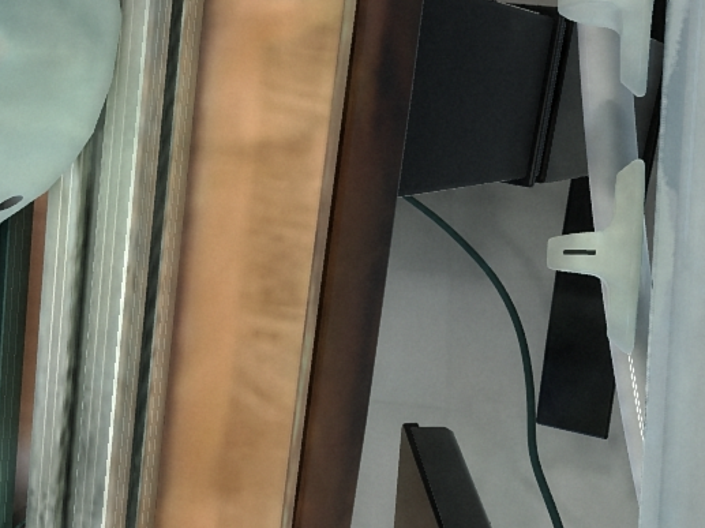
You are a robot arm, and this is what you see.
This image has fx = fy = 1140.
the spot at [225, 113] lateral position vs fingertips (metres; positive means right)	0.009
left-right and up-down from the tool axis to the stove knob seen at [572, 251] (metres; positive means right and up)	[0.107, -0.023]
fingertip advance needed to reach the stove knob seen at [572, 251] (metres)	0.158
